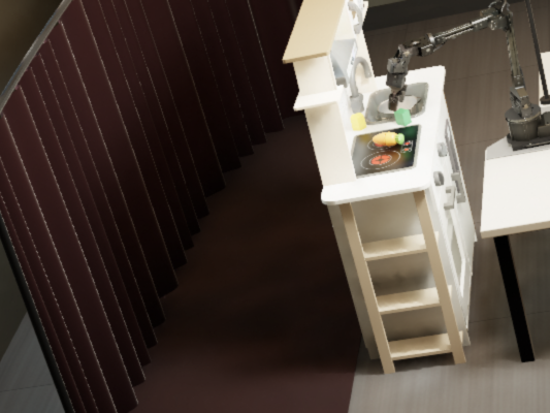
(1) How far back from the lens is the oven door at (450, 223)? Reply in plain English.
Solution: The photo places the oven door at (450, 223) at a depth of 458 centimetres.
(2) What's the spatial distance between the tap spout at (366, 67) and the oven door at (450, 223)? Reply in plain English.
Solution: Going straight from the tap spout at (366, 67) to the oven door at (450, 223) covers 54 centimetres.
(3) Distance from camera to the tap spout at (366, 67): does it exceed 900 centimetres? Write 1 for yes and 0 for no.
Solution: 0
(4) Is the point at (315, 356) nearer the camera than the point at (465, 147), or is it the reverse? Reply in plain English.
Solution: Measured from the camera, the closer of the point at (315, 356) and the point at (465, 147) is the point at (315, 356).
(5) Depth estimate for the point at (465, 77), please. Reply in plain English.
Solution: Measured from the camera, the point at (465, 77) is 620 centimetres away.
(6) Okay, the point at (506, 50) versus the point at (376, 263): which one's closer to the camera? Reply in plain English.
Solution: Of the point at (506, 50) and the point at (376, 263), the camera is closer to the point at (376, 263).
